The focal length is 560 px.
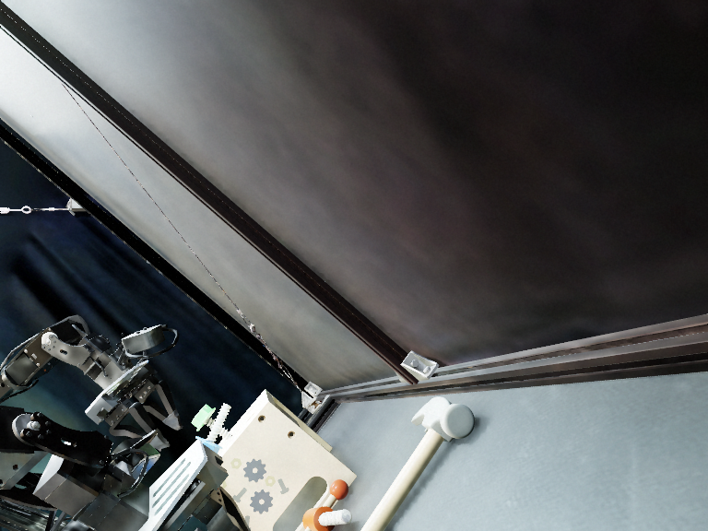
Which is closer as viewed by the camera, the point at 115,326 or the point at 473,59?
the point at 473,59

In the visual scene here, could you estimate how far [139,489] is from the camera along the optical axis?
45.6cm

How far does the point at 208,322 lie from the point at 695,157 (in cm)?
105.7

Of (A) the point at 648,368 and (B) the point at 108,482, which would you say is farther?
(B) the point at 108,482

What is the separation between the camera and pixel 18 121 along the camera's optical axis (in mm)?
1056

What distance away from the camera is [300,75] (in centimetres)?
34.8

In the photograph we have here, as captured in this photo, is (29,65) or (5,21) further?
(29,65)

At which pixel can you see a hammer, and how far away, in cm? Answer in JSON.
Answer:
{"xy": [445, 416], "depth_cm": 44.1}

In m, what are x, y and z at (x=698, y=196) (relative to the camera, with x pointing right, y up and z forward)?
(0.143, 0.029, 0.231)

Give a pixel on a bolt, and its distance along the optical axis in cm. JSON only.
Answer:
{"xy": [317, 522], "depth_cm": 54.6}

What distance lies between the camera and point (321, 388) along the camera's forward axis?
1.144 meters

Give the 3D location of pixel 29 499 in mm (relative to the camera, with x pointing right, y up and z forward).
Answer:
(-240, -173, 411)

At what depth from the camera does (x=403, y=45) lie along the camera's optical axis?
27.3 cm

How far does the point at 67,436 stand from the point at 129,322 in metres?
0.747

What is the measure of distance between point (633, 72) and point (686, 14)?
2.8cm

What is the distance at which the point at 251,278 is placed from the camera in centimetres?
82.4

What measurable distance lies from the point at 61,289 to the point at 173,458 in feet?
1.311

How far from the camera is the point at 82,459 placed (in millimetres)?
406

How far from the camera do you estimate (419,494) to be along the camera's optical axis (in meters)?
0.443
